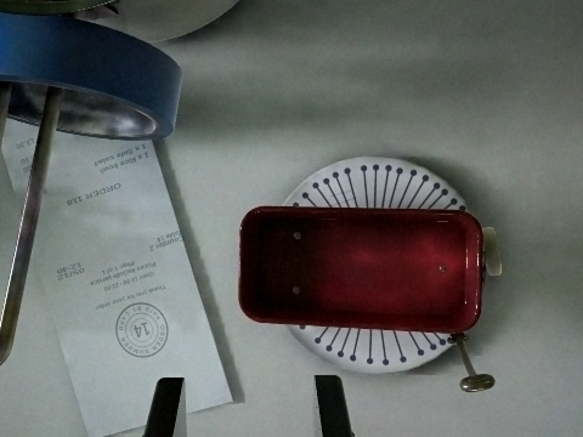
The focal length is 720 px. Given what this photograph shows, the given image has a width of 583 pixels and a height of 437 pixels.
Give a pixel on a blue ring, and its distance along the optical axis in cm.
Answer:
(95, 64), 26.3 cm

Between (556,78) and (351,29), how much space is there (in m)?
0.097

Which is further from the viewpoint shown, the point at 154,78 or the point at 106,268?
the point at 106,268

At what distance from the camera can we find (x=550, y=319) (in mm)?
336

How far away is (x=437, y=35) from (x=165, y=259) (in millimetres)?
171

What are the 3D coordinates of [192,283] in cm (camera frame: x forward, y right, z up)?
(35.9, -5.0, -3.3)

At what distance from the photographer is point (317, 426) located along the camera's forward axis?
6.43 inches

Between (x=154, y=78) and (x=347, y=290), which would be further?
(x=347, y=290)

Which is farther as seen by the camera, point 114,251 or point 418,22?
point 114,251

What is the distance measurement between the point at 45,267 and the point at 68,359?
0.050m

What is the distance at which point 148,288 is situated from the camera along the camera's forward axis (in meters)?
0.363

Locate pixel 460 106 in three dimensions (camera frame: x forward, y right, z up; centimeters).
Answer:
(34.0, 7.9, 5.3)

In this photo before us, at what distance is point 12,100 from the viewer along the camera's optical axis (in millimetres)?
323

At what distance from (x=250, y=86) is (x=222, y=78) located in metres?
0.015

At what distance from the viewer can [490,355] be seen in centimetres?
34.1

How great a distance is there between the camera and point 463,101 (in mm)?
340

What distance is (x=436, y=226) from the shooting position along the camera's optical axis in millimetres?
306

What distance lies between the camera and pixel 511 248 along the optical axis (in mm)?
338
